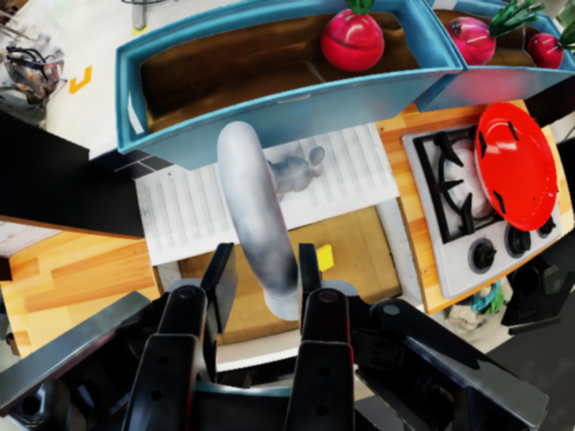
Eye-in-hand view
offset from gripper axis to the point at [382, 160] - 12.8 cm right, then 1.5 cm up
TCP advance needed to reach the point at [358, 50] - 9.9 cm
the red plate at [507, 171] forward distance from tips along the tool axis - 17.8 cm
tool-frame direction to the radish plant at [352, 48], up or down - up
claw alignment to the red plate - 30.8 cm right, then 2.1 cm up
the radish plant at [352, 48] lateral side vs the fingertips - right
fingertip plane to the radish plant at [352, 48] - 9.8 cm
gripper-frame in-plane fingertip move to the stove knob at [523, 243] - 33.8 cm right, then 7.1 cm down
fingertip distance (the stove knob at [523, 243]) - 37.2 cm
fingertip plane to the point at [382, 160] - 21.8 cm
